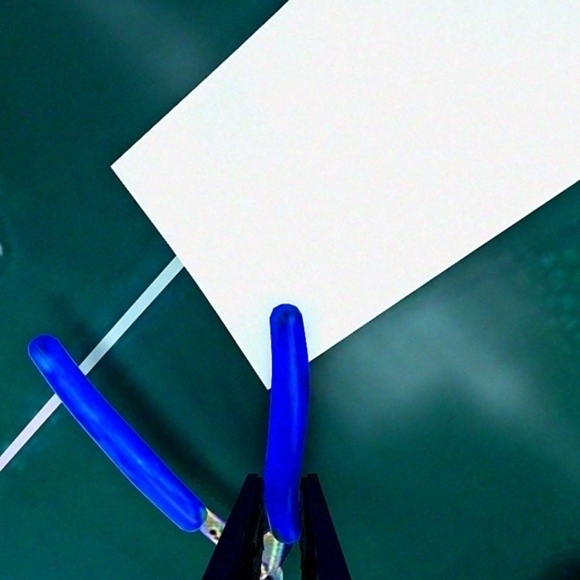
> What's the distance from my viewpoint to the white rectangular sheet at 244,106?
12.5 cm
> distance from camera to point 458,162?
12.6 cm
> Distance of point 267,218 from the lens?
13.6 cm
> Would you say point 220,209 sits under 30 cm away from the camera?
yep
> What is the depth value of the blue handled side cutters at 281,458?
13.8 cm
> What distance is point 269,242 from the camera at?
13.8 cm
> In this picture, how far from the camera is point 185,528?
15.2 cm
